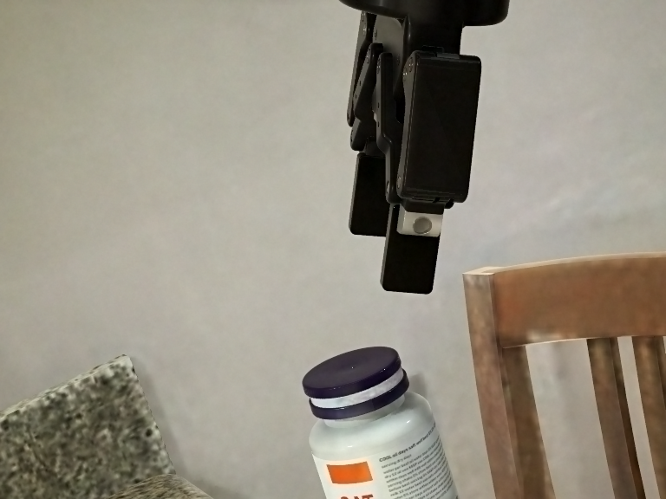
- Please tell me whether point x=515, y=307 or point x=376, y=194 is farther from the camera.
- Point x=515, y=307
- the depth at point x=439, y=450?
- 86 cm
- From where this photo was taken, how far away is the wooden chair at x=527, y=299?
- 190 cm
